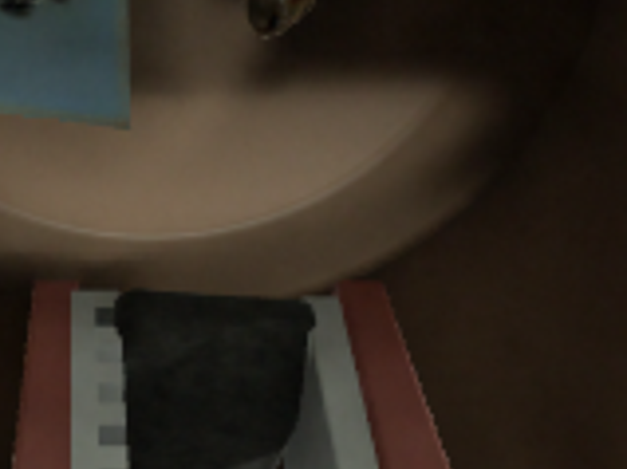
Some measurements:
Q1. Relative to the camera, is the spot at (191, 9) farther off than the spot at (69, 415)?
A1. Yes.

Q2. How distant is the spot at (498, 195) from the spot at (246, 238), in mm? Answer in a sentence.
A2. That's roughly 31 mm.

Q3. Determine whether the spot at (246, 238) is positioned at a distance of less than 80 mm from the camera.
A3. No.

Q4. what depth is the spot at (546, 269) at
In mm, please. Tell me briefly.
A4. 139 mm, roughly.

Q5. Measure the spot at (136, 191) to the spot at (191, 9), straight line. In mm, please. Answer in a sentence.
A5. That's roughly 27 mm.

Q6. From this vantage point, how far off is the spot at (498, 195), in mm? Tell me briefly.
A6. About 150 mm from the camera.

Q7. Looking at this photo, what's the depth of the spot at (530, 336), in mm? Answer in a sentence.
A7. The depth is 137 mm.

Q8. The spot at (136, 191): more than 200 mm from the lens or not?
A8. No.

